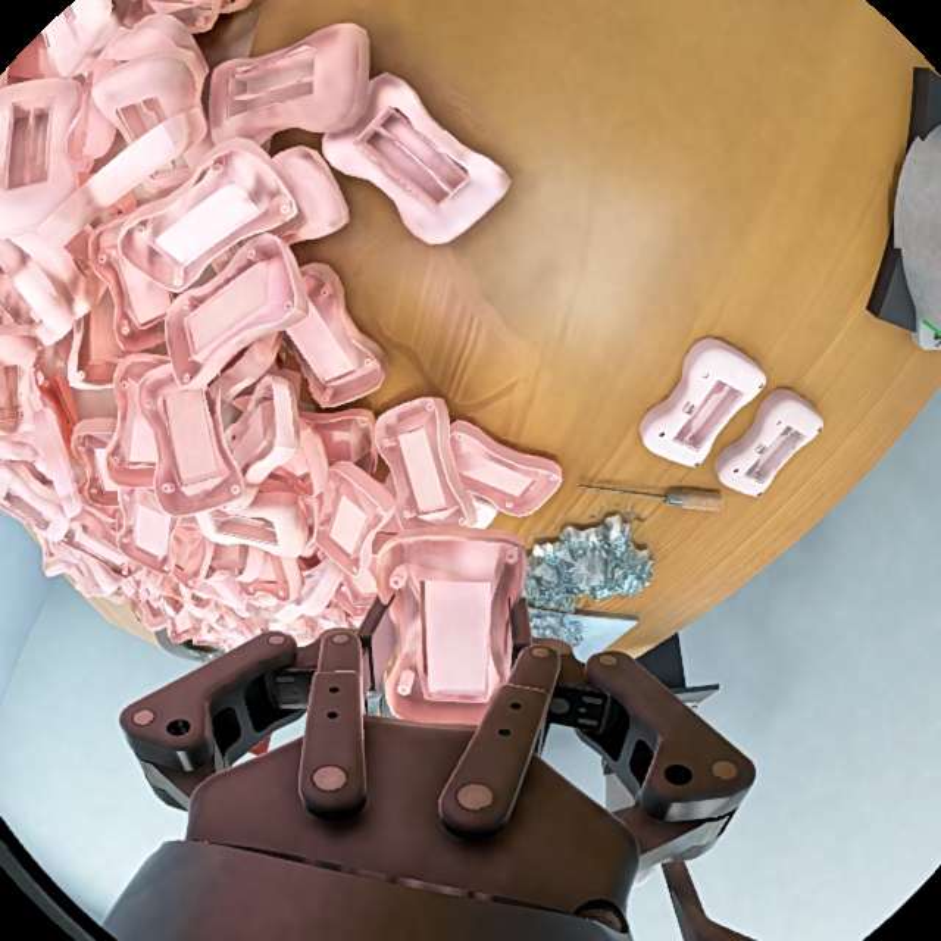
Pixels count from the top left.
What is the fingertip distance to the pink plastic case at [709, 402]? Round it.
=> 20 cm.
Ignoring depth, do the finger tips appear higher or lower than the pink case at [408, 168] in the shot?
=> Lower.
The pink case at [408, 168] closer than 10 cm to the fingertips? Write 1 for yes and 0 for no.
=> 0
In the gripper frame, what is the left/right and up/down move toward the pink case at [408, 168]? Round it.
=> 2 cm left / 20 cm up.
